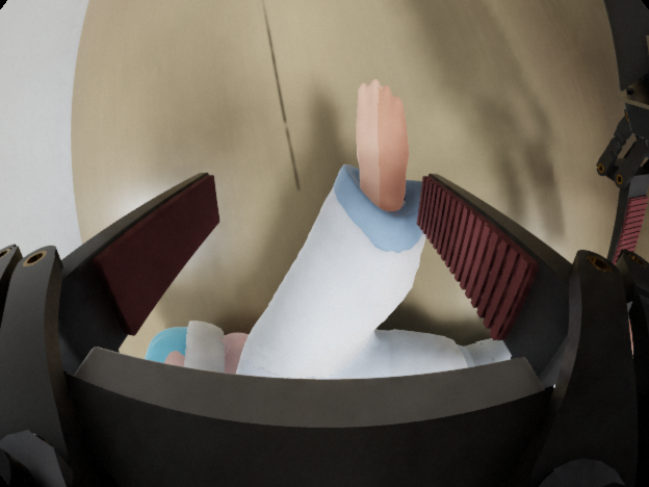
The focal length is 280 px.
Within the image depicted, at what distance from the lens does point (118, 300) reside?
0.047 meters

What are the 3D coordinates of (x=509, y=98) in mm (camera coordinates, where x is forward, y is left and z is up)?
(168, -152, 119)

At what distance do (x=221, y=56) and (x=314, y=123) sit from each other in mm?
133

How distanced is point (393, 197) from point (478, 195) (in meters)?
0.109

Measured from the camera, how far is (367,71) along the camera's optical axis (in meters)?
0.194

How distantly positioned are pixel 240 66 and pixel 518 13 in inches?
10.77

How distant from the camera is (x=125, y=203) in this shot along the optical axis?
0.939 ft

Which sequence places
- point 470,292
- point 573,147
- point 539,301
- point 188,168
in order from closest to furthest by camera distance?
point 539,301, point 470,292, point 573,147, point 188,168

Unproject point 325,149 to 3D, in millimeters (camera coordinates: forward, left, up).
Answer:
(215, 0, 77)

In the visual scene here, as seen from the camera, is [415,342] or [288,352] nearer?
[288,352]

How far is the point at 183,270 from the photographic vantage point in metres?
0.276

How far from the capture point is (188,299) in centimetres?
28.2

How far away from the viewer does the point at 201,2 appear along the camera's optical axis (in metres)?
0.213

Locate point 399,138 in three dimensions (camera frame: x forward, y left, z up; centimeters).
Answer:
(11.7, -3.5, 4.8)

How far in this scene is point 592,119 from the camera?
145 millimetres

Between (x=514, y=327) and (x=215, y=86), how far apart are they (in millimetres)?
292

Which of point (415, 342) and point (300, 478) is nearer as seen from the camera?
point (300, 478)

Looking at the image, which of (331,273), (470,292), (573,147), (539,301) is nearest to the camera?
(539,301)

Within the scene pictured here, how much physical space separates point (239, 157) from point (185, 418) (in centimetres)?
24.5

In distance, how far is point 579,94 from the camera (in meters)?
0.144

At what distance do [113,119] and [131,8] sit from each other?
19.8cm

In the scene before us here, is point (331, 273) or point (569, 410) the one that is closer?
point (569, 410)

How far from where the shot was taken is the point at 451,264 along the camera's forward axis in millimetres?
79
